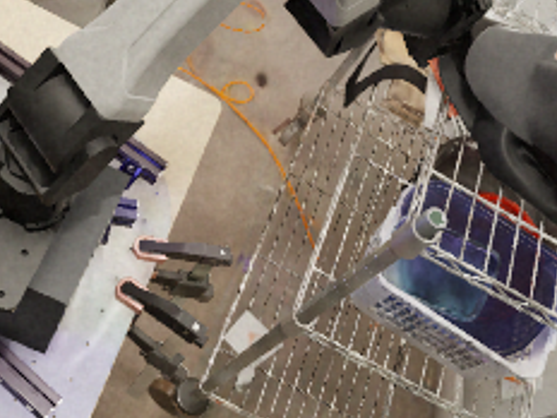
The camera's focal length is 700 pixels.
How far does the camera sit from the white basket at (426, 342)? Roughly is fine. 1.0 m
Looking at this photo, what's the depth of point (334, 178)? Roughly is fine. 2.1 m
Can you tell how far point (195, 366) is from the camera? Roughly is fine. 1.6 m
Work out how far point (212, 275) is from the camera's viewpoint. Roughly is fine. 1.8 m
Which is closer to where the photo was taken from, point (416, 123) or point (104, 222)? Point (104, 222)
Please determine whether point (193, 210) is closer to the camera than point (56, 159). No
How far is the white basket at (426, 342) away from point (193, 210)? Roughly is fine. 0.9 m
